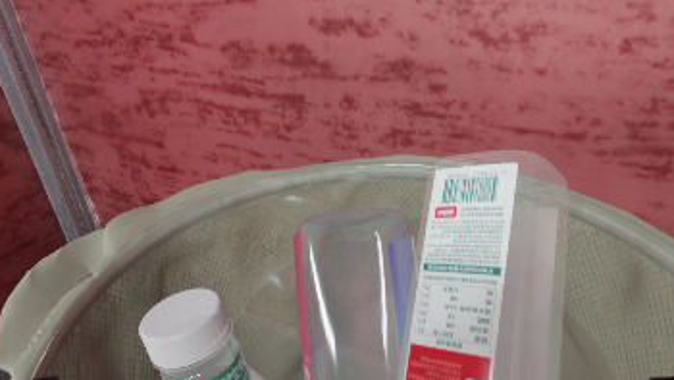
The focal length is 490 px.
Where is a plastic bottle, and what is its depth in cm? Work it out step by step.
Pixel: (486, 309)
Edge pixels: (400, 361), (560, 371)
Apparent size = √((560 - 400)² + (371 - 361)²) = 160 px
Physical size ≈ 7.0 cm
Distance = focal length × physical size / apparent size = 490 × 7.0 / 160 = 21.4 cm
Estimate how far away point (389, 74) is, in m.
0.373
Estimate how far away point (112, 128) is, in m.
0.583
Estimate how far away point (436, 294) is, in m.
0.213
